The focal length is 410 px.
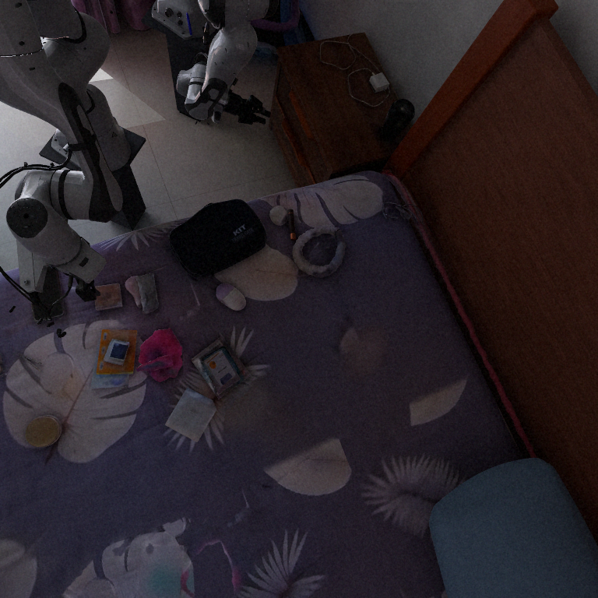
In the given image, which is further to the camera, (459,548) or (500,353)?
(500,353)

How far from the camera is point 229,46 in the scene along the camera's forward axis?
3.634ft

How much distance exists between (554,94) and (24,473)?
60.43 inches

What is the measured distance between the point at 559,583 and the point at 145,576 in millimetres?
1027

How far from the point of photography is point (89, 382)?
108.8 cm

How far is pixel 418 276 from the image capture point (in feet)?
4.356

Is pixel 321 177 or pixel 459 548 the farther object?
pixel 321 177

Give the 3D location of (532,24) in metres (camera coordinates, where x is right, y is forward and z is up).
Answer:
(0.518, 0.898, 0.607)

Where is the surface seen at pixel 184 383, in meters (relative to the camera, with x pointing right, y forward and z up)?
(-0.320, 1.131, -0.235)

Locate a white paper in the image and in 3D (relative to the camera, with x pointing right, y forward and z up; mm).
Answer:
(195,409), at (-285, 1112, -302)

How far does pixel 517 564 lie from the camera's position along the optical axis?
1017mm

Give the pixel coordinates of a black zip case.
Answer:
(202, 256)

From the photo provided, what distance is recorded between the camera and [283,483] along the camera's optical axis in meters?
1.106

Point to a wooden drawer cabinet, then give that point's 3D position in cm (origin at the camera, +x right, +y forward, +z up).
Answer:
(279, 111), at (-8.4, 171.2, 79.0)

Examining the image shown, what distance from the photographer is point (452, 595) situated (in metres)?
1.016

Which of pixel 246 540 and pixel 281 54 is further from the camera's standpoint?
pixel 281 54

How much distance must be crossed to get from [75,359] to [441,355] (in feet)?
3.484

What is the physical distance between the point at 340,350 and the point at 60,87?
919 mm

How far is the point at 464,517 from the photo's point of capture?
3.435 feet

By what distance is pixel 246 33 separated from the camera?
109.5 cm
